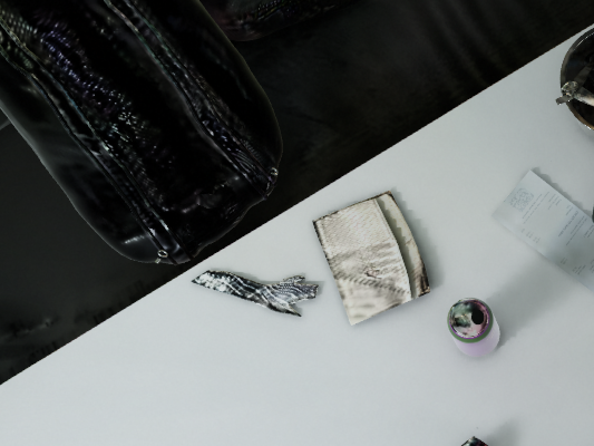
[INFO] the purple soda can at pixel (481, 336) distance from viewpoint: 3.63 m
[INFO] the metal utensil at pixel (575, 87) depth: 3.69 m
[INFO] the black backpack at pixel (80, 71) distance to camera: 3.81 m
